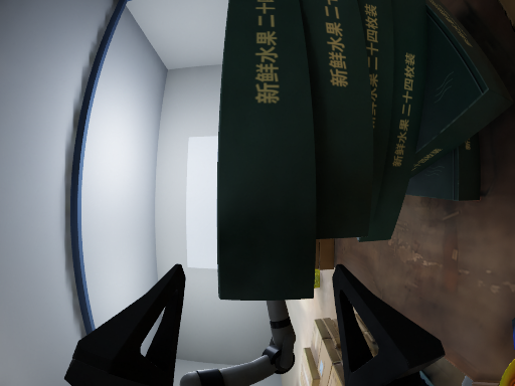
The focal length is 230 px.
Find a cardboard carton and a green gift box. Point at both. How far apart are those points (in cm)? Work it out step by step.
Cardboard carton: pixel (312, 380), depth ≈ 139.7 cm
Green gift box: pixel (253, 54), depth ≈ 15.6 cm
Difference in the image plane ≈ 169.1 cm
Depth difference = 139.7 - 15.6 = 124.1 cm
Straight-line distance = sqrt(difference in the image plane^2 + depth difference^2) = sqrt(169.1^2 + 124.1^2) = 209.8 cm
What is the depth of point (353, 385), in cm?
8.1
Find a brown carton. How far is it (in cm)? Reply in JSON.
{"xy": [328, 256], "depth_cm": 103.4}
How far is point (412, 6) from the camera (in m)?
0.186
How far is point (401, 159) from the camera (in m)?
0.289
